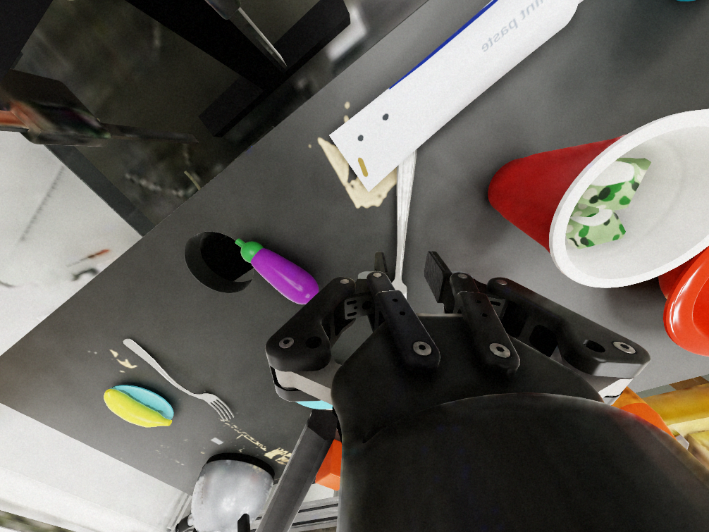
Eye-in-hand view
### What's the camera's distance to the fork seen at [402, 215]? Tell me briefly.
Roughly 195 mm from the viewpoint.

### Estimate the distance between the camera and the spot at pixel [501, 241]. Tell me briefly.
Estimated at 209 mm.

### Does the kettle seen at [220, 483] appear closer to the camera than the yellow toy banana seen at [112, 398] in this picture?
No.

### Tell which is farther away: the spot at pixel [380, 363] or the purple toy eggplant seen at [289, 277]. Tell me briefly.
The purple toy eggplant seen at [289, 277].

